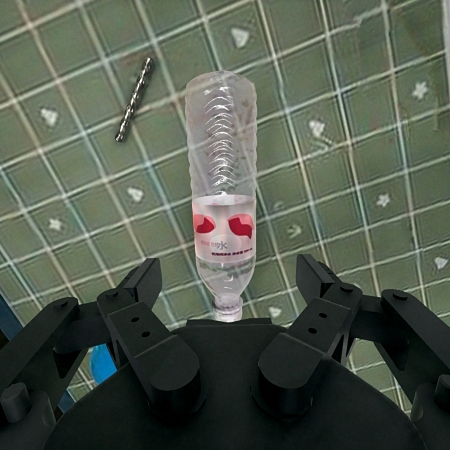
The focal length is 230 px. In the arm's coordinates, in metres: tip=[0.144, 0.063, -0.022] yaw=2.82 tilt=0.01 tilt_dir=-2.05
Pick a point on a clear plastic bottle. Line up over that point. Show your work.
Clear plastic bottle: at (229, 237)
Spot straight below the gripper: (227, 241)
Error right in the image ≈ 0.002 m
Error up in the image ≈ 0.004 m
Image right, in the arm's axes = (cos(yaw), sin(yaw)) = (cos(2.82), sin(2.82)) = (-0.949, 0.316)
Image up, in the arm's axes = (-sin(yaw), cos(yaw)) = (-0.316, -0.949)
Move = error right × image right + error up × image up = 0.002 × (-0.949, 0.316) + 0.004 × (-0.316, -0.949) = (-0.003, -0.003) m
New position = tip + move = (0.144, 0.063) + (-0.003, -0.003) = (0.141, 0.060) m
Distance to move = √((-0.003)² + (-0.003)²) = 0.004 m
Already lined up (within 0.02 m)? 0.004 < 0.02, so yes
